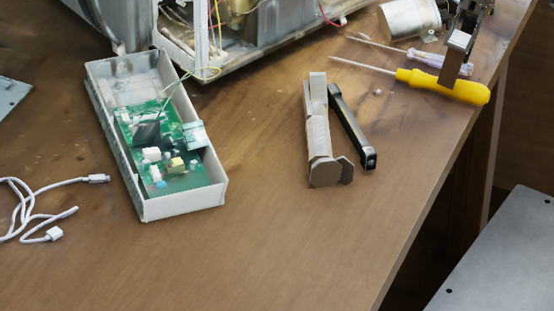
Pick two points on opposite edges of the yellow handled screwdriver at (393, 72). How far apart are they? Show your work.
Actual size: about 21.8 cm
Edges: (327, 56), (489, 97)
Size in pixels = sqrt((489 - 327)^2 + (97 - 56)^2) = 167 px
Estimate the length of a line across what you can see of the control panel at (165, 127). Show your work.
Actual size: about 10.8 cm
Edges: (112, 150), (197, 115)
Size in pixels = sqrt((197 - 112)^2 + (150 - 115)^2) = 92 px
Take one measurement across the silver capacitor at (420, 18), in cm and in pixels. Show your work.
Actual size: about 9.4 cm
Edges: (381, 30), (448, 11)
Size in pixels = sqrt((448 - 381)^2 + (30 - 11)^2) = 70 px
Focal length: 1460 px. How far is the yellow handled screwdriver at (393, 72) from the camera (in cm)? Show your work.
Depth = focal length * actual size / size in pixels = 1460 * 21.8 / 167 = 190.6 cm
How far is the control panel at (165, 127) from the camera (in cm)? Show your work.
Depth = focal length * actual size / size in pixels = 1460 * 10.8 / 92 = 171.4 cm
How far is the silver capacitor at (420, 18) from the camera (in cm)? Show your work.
Depth = focal length * actual size / size in pixels = 1460 * 9.4 / 70 = 196.1 cm
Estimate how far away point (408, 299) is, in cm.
260.7
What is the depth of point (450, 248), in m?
2.642
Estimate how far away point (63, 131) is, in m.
1.758
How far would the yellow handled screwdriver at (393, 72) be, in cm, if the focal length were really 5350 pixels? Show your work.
Depth = focal length * actual size / size in pixels = 5350 * 21.8 / 167 = 698.4 cm
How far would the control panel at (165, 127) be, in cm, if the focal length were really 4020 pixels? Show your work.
Depth = focal length * actual size / size in pixels = 4020 * 10.8 / 92 = 471.9 cm
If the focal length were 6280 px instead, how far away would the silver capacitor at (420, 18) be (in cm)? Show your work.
Depth = focal length * actual size / size in pixels = 6280 * 9.4 / 70 = 843.3 cm
